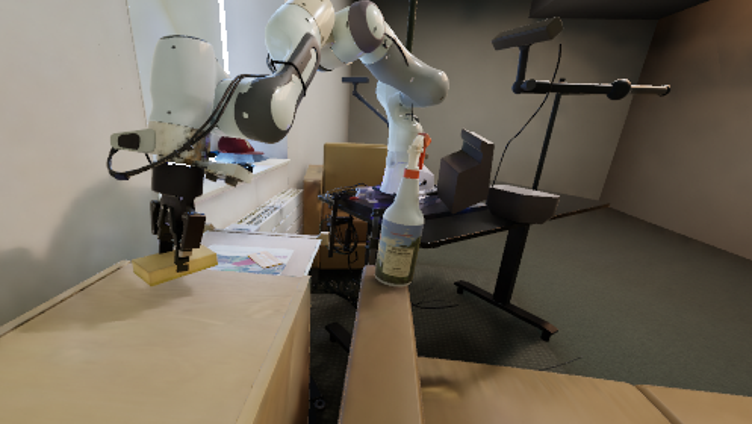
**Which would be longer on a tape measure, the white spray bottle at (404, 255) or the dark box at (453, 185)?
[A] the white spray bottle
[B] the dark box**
B

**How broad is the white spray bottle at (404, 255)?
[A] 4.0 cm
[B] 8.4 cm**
B

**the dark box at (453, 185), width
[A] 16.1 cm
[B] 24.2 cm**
A

